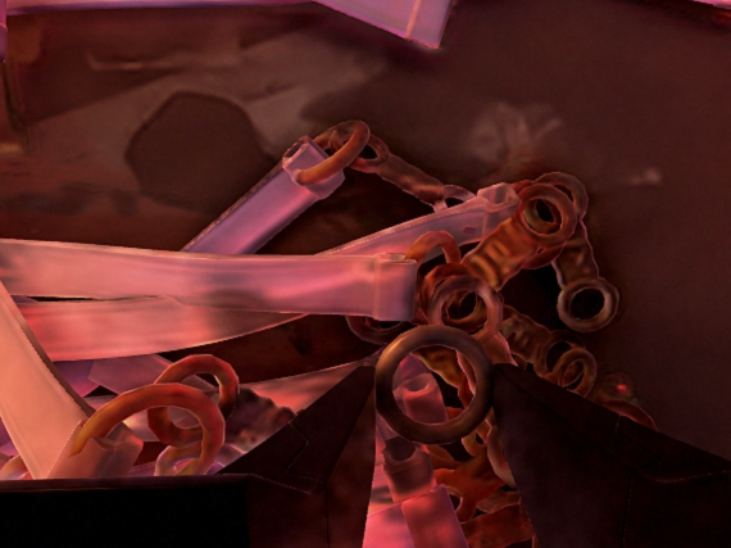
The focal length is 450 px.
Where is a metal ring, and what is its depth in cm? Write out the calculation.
Position in the image: (484, 362)
Endpoints: (435, 325), (435, 445)
Size in the image = 445 − 325 = 120 px
Physical size ≈ 2.8 cm
Distance = focal length × physical size ÷ size in the image = 450 × 2.8 ÷ 120 = 10.5 cm
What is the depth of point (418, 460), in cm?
10.5
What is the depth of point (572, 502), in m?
0.068
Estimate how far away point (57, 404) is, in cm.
9.4
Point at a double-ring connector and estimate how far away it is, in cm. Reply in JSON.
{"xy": [575, 253], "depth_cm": 15.0}
